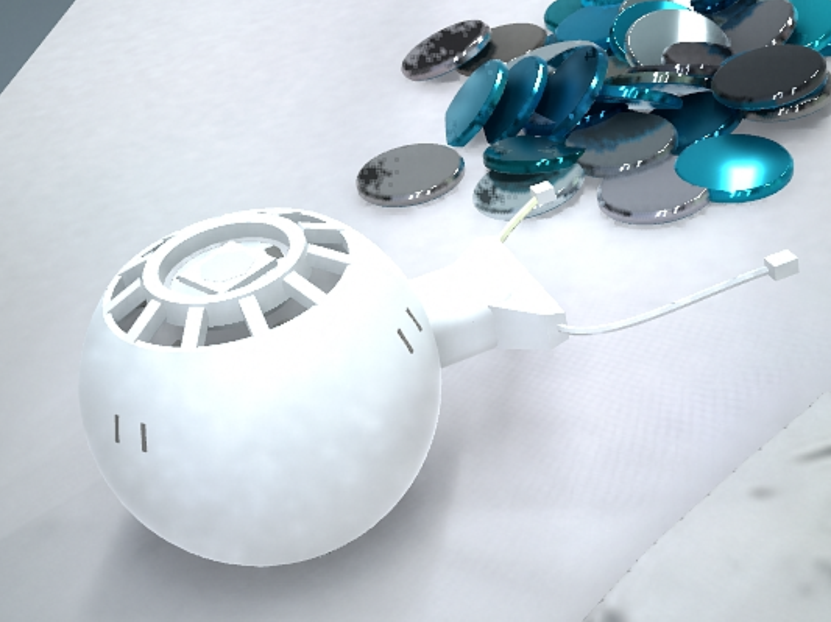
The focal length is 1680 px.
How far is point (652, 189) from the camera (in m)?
0.385
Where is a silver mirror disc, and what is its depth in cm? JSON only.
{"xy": [791, 109], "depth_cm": 40.0}
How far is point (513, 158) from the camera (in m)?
0.402
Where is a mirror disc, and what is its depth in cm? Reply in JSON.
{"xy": [764, 161], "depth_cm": 38.7}
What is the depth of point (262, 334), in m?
0.273
